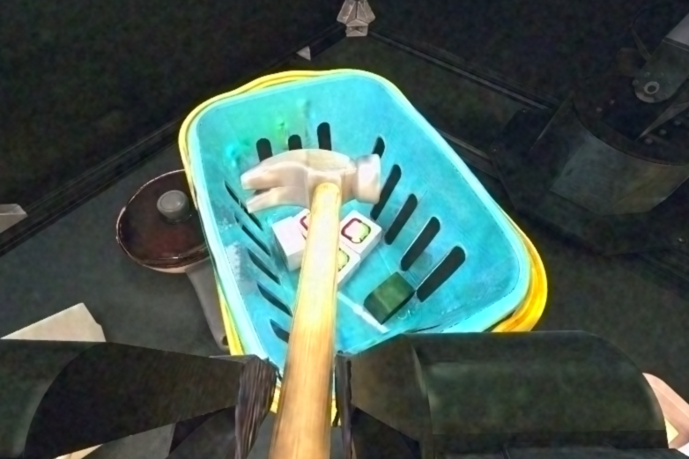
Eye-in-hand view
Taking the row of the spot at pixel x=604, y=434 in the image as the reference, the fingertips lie above it.
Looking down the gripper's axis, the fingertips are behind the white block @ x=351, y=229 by 0.228 m.
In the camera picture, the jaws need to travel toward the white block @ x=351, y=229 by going up.
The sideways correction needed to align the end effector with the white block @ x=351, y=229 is 0.024 m right.
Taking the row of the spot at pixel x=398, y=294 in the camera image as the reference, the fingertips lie below it.
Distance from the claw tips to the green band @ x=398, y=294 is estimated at 0.199 m.
